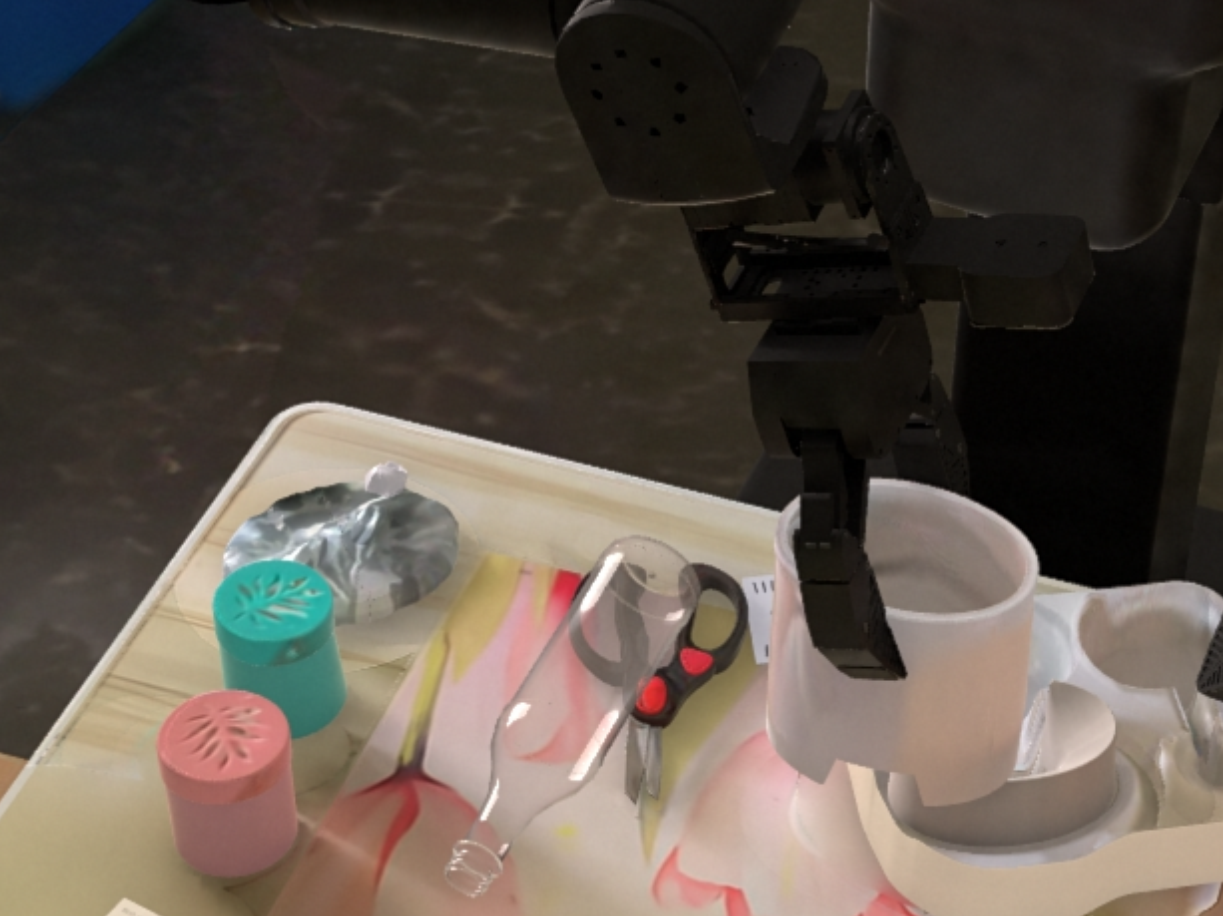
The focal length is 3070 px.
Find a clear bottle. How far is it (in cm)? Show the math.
Location: (591, 689)
Endpoints: (456, 889), (672, 547)
Span in the image = sqrt((672 - 456)^2 + (889 - 547)^2) = 404 px
Physical span: about 21.9 cm
Depth = focal length * physical span / span in the image = 3070 * 21.9 / 404 = 166.4 cm
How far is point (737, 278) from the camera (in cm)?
139.0
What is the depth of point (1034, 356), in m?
1.975
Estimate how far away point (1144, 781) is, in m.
1.594
